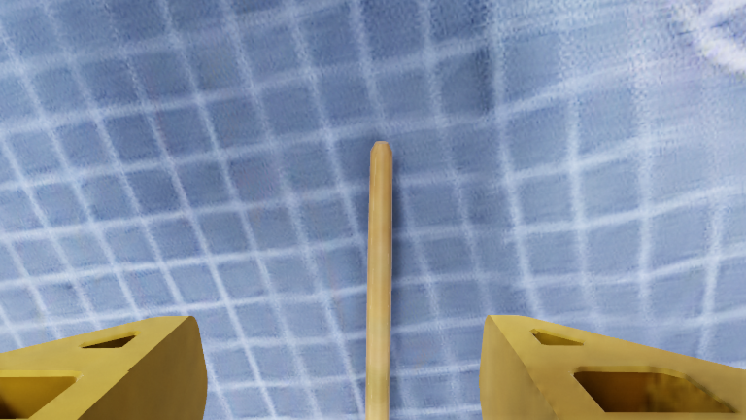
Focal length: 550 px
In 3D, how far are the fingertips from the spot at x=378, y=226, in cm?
about 5cm
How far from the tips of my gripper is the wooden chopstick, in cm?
about 5cm
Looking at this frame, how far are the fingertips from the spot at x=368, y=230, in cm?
about 5cm
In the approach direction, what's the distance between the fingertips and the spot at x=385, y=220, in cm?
about 5cm
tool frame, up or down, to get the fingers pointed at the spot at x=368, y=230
down
